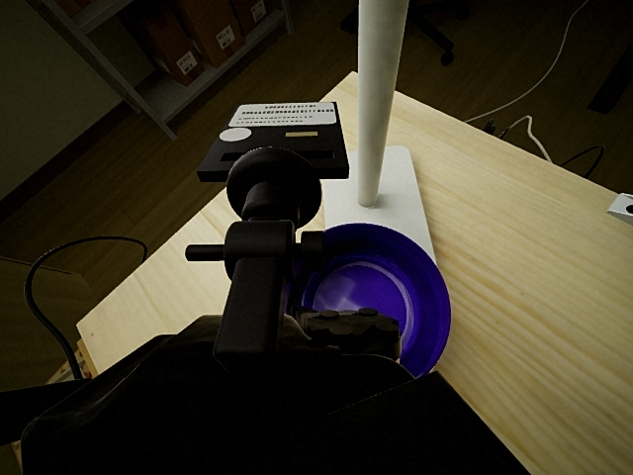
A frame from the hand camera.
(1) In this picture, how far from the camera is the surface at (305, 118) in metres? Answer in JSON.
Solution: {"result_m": 0.077}
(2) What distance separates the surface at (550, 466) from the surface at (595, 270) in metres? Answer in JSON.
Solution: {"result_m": 0.130}
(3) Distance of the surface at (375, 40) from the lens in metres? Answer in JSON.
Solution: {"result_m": 0.089}
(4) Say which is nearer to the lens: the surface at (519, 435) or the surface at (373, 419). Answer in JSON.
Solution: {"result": "surface at (373, 419)"}
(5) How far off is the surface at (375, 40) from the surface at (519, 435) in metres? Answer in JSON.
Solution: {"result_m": 0.226}
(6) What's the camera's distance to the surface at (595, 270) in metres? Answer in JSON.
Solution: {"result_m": 0.178}
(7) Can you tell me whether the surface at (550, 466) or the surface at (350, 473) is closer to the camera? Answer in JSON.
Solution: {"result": "surface at (350, 473)"}
